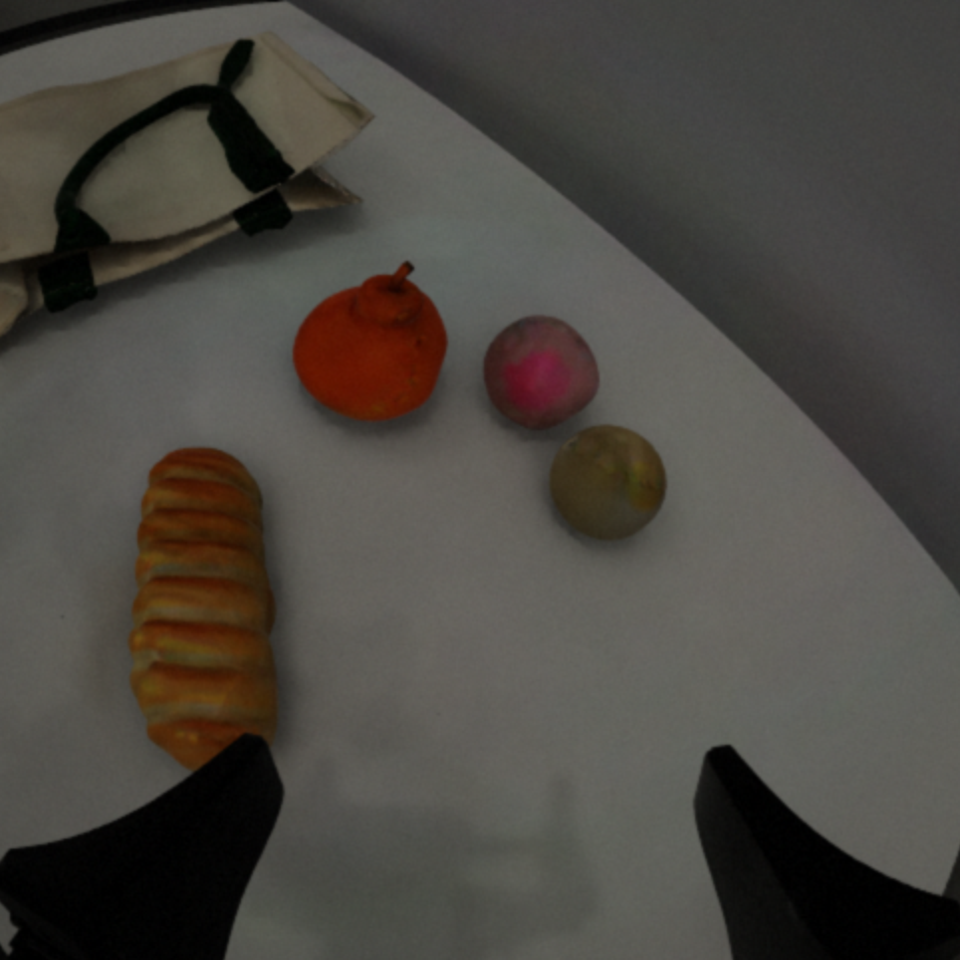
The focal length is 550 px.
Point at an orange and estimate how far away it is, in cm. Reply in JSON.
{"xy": [397, 343], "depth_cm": 28.4}
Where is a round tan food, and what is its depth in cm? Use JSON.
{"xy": [592, 473], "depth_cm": 29.2}
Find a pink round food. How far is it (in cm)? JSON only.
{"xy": [558, 383], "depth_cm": 31.6}
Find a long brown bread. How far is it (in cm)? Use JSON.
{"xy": [220, 674], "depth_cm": 17.4}
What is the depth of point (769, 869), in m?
0.06
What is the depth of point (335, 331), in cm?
27.7
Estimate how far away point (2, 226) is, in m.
0.22
